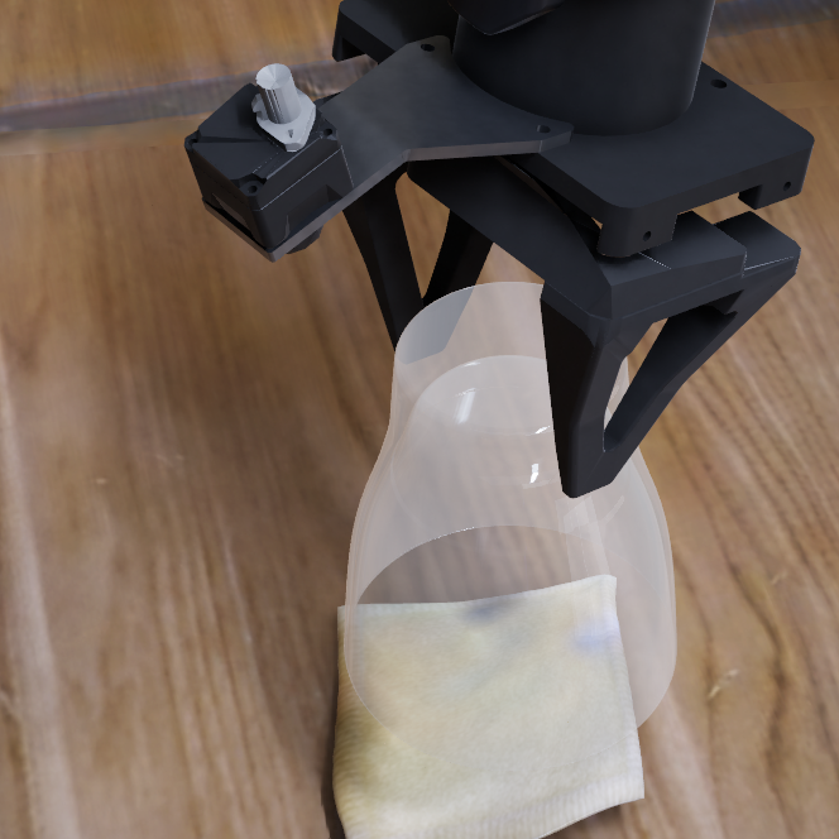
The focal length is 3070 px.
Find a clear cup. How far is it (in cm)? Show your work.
Position in the image: (498, 626)
Endpoints: (510, 282), (510, 772)
Size in pixels = 772 − 282 = 490 px
Real size ≈ 12.8 cm
Depth = focal length × real size ÷ size in pixels = 3070 × 12.8 ÷ 490 = 80.2 cm
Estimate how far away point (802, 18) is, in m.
1.11
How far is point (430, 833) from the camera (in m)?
0.83
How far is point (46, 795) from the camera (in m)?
0.86
